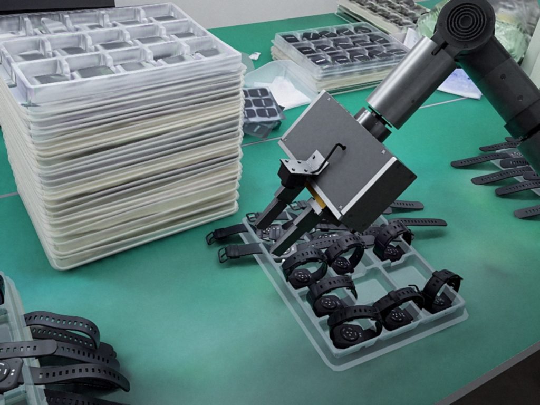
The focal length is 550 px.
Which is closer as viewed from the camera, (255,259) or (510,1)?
(255,259)

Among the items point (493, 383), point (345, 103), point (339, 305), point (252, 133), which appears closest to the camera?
point (339, 305)

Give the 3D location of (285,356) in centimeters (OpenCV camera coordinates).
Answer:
(1.9, 19.9, 70.5)

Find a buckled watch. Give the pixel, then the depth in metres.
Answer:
[320, 305], 0.762 metres

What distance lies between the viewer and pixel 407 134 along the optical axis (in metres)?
1.186

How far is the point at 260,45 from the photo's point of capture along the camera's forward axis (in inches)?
59.13

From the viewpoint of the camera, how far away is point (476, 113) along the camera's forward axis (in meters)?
1.291

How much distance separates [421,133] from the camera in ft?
3.920

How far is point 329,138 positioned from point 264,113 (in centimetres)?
56.6

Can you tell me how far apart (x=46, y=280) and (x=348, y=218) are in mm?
463

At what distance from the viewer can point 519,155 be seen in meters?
1.111

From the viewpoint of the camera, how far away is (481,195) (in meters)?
1.028

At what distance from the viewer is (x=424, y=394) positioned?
67.9 centimetres

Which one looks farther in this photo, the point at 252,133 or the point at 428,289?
the point at 252,133

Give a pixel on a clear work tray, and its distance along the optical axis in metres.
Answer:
(424, 325), 0.747 metres

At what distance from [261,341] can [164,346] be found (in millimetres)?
126

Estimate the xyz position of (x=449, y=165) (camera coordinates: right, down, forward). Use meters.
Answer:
(0.362, -0.075, 1.101)

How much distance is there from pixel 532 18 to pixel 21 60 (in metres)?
1.454

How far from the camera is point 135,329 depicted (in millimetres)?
717
